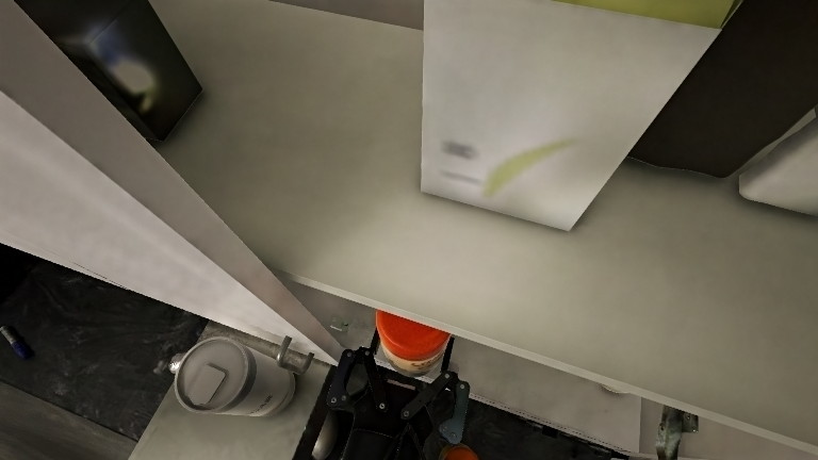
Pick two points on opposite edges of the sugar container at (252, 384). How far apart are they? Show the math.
True span ≈ 8.7 cm
Edge pixels: (232, 415), (237, 341)
Apparent span = √((237 - 232)² + (415 - 341)²) = 74 px
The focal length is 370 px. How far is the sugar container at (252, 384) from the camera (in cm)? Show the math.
Depth = focal length · true span / apparent span = 370 · 8.7 / 74 = 43.5 cm
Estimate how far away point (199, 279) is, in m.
0.26
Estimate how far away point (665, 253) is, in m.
0.27
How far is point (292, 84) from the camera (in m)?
0.36
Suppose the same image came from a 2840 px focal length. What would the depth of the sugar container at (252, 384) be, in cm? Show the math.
Depth = focal length · true span / apparent span = 2840 · 8.7 / 74 = 333.9 cm
